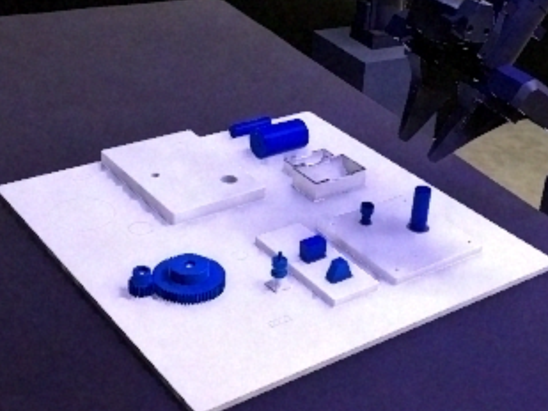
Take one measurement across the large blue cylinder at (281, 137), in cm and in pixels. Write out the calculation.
Actual size ~ 6.5 cm
Edges: (250, 145), (308, 131)
Size in the image = sqrt((308 - 250)**2 + (145 - 131)**2) = 60 px
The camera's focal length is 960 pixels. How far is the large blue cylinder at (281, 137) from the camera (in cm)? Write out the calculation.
Distance from the camera = focal length * actual size / size in the image = 960 * 6.5 / 60 = 104.0 cm
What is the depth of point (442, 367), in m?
0.748
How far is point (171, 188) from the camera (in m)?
0.932
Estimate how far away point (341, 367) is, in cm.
74.0
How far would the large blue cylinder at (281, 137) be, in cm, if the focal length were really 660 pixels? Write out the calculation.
Distance from the camera = focal length * actual size / size in the image = 660 * 6.5 / 60 = 71.5 cm
